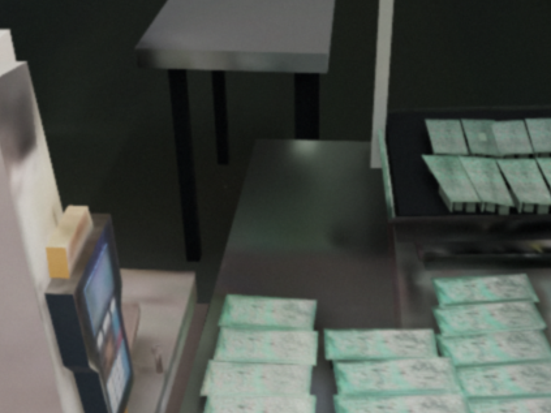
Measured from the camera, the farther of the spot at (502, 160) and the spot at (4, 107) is the spot at (502, 160).
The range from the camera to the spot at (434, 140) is 132.5 cm.
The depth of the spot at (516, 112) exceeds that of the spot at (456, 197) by 28.9 cm.
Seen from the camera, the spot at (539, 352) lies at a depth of 100.1 cm.
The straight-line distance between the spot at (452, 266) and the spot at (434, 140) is 24.4 cm.
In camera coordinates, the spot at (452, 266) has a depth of 118.0 cm.
